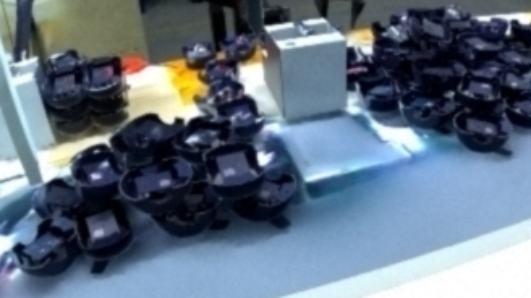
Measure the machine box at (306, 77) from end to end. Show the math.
Actual size ≈ 18.0 cm
Opposite edges: (300, 21), (311, 113)
Apparent size = sqrt((311 - 300)^2 + (113 - 21)^2) = 93 px
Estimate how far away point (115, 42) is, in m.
2.146
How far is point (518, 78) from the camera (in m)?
1.018
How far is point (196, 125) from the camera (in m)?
0.787
